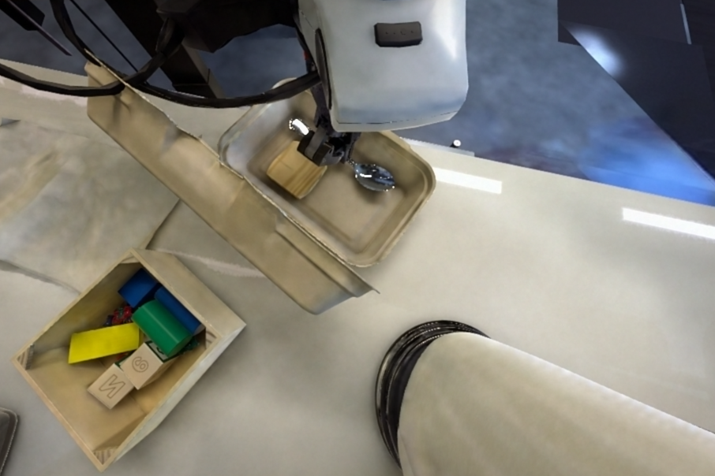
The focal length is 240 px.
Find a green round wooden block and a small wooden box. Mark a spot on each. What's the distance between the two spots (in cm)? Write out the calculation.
Green round wooden block: at (170, 337), depth ≈ 24.3 cm
Small wooden box: at (157, 398), depth ≈ 25.7 cm
Gap across the image ≈ 7.5 cm
Depth gap = 25.7 - 24.3 = 1.4 cm
Straight-line distance = √(gap across the image² + depth gap²) = √(7.5² + 1.4²) = 7.6 cm
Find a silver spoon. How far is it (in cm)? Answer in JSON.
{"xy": [383, 179], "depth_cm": 31.1}
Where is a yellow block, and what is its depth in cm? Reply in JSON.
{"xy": [88, 346], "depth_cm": 24.5}
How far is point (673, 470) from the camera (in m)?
0.08
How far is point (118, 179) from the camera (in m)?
0.32
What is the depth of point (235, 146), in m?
0.31
